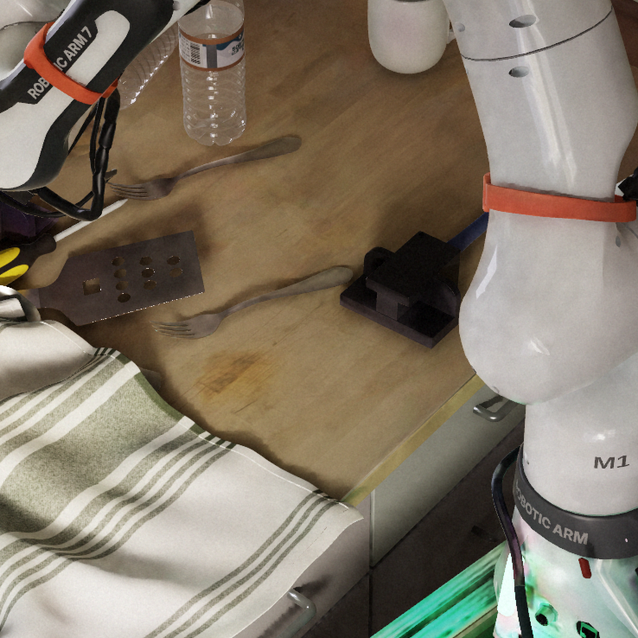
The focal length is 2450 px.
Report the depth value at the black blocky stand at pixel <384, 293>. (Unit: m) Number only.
2.16

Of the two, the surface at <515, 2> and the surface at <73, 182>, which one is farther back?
surface at <73, 182>

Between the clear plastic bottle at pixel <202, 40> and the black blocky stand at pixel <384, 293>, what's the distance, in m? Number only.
0.31

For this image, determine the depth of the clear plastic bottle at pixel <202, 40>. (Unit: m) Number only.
2.27

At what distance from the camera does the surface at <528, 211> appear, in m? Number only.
1.68

